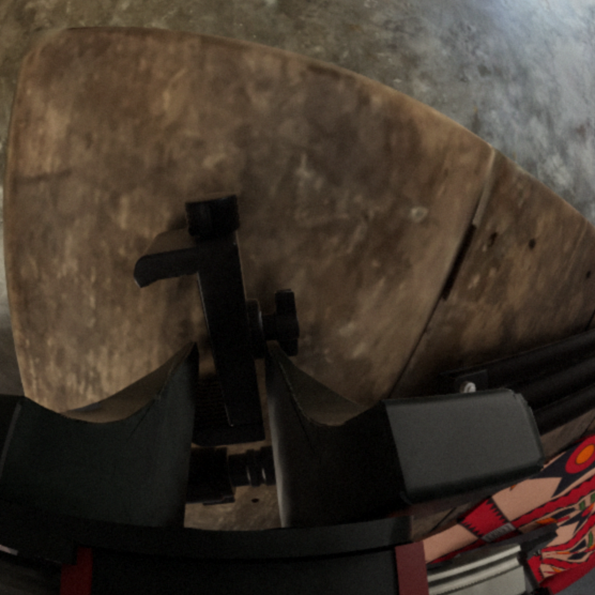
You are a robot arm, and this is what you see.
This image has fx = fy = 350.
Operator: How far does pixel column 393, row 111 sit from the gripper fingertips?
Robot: About 11.0 centimeters.
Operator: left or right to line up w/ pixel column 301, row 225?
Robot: It's right for pixel column 301, row 225.
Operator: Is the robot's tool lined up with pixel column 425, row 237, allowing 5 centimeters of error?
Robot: No.
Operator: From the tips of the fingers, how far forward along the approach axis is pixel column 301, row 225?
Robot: About 2.5 centimeters, forward only.
